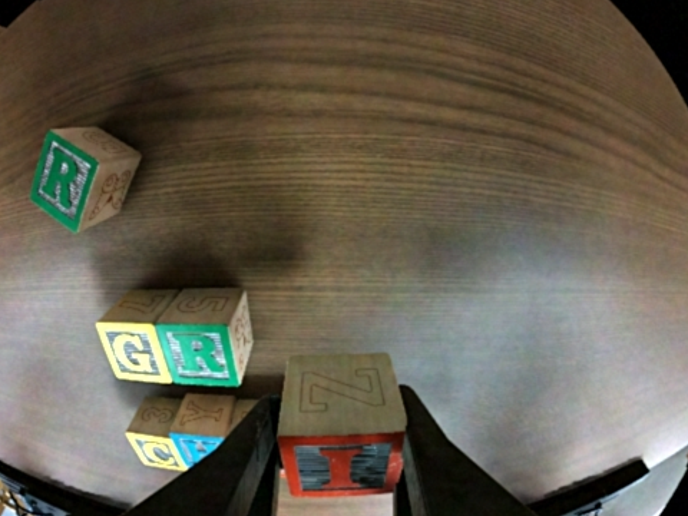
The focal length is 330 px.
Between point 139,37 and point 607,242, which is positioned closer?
point 139,37

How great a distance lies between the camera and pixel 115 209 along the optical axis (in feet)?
0.369

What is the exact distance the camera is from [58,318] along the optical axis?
13.2 cm

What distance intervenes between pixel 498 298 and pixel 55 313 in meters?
0.236

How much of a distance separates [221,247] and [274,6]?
0.098 meters

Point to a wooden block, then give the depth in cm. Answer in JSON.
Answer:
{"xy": [159, 446], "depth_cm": 12.9}

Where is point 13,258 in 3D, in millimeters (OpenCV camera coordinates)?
(-186, -6, 118)

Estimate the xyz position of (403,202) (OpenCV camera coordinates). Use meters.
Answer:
(0.023, -0.022, 0.125)

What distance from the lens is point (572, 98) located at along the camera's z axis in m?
0.111

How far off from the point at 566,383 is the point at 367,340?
145mm

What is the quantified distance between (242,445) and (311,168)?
9.5cm

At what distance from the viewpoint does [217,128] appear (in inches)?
4.35

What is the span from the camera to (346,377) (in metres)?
0.081

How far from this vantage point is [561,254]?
137 mm

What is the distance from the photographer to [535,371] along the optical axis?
0.534 feet

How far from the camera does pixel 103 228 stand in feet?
0.391

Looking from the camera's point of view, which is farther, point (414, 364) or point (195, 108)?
point (414, 364)
